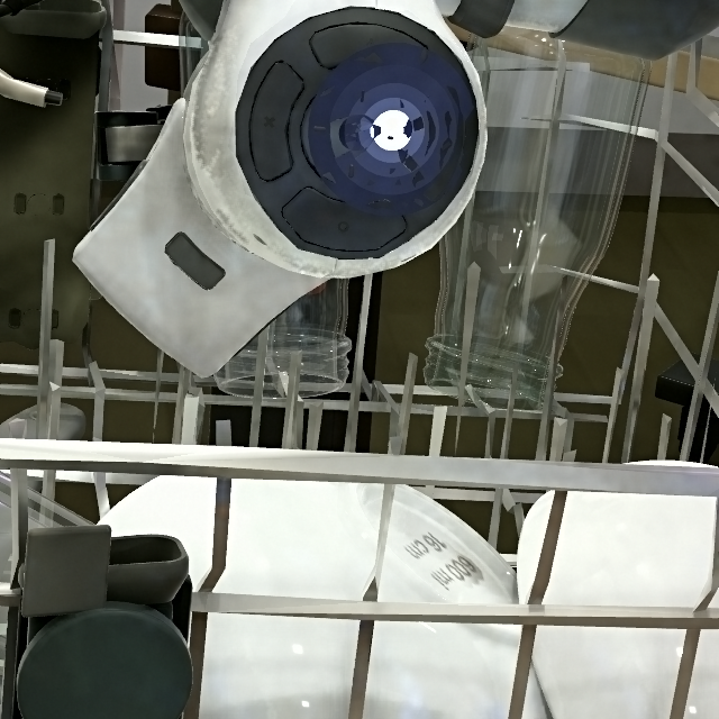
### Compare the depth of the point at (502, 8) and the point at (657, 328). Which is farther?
It's the point at (657, 328).

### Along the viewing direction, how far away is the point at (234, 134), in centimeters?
Estimated at 69.1 cm.

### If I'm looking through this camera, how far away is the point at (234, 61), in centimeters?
It's roughly 69.5 cm from the lens.

